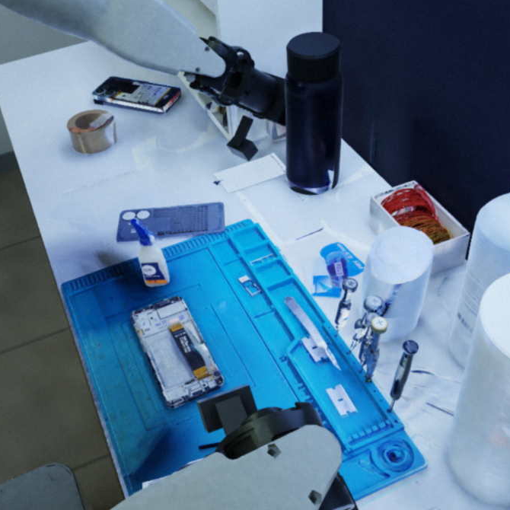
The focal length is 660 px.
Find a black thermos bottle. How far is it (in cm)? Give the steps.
Position in the image: (302, 120)
Opposite edges: (286, 132), (341, 132)
Apparent span = 341 - 286 = 55 px
Actual span ≈ 8.1 cm
Depth = focal length × actual span / apparent span = 660 × 8.1 / 55 = 97.2 cm
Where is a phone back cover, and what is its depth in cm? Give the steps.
Position in the image: (167, 216)
Opposite edges: (118, 226), (224, 217)
Apparent span = √((224 - 118)² + (226 - 217)²) = 106 px
Actual span ≈ 16.6 cm
Depth = focal length × actual span / apparent span = 660 × 16.6 / 106 = 103.4 cm
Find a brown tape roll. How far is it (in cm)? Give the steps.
Position in the image: (88, 127)
Opposite edges: (70, 137), (116, 125)
Apparent span = √((116 - 70)² + (137 - 125)²) = 48 px
Actual span ≈ 8.4 cm
Depth = focal length × actual span / apparent span = 660 × 8.4 / 48 = 115.5 cm
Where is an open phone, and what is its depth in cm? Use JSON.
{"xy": [148, 96], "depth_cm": 126.2}
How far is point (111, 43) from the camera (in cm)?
86.7
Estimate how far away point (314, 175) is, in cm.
100.0
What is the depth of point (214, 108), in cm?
119.6
